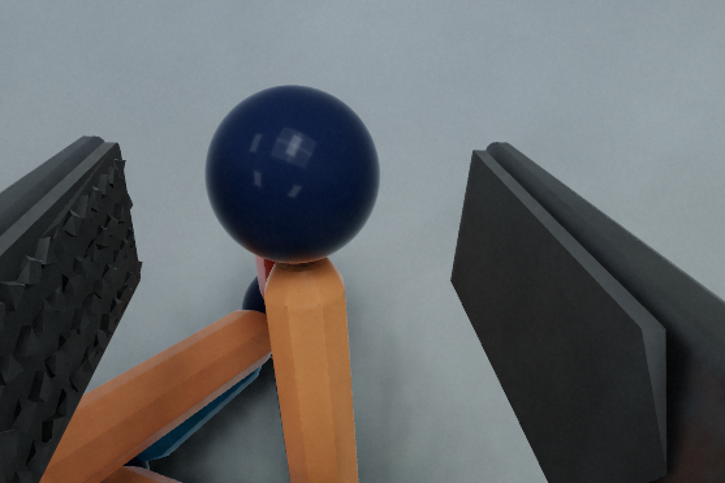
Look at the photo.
The distance between the lens and the orange stick at 319,319 is 109 millimetres.
In reality, the dark blue ball at 276,151 is 32 millimetres wide.
The z-distance from the camera to the dark blue ball at 276,151 is 88 millimetres.
